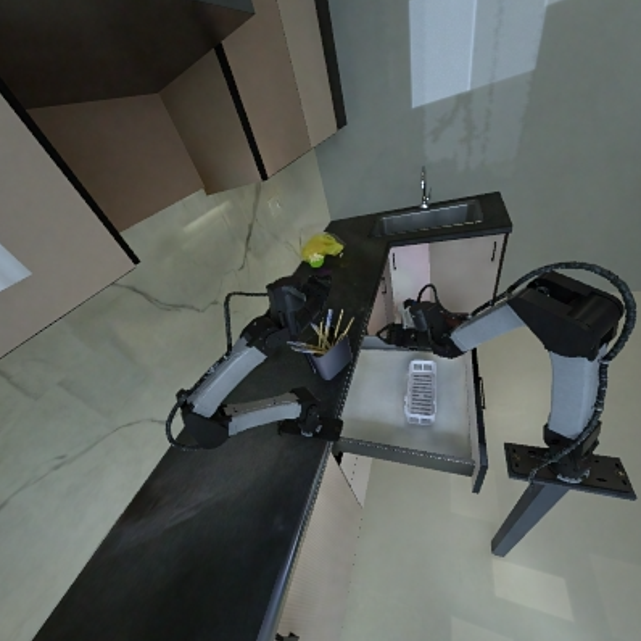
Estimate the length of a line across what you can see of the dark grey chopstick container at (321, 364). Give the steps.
Physical size ≈ 16.6 cm
Opposite edges: (311, 370), (349, 345)
Apparent size = sqrt((349 - 311)^2 + (370 - 345)^2) = 45 px
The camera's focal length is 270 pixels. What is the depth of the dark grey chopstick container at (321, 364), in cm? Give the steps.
Distance = focal length * physical size / apparent size = 270 * 16.6 / 45 = 99.6 cm
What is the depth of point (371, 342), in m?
1.281
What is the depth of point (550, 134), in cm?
152.4
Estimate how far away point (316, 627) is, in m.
0.817
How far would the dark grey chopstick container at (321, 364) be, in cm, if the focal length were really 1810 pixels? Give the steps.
Distance = focal length * physical size / apparent size = 1810 * 16.6 / 45 = 667.7 cm
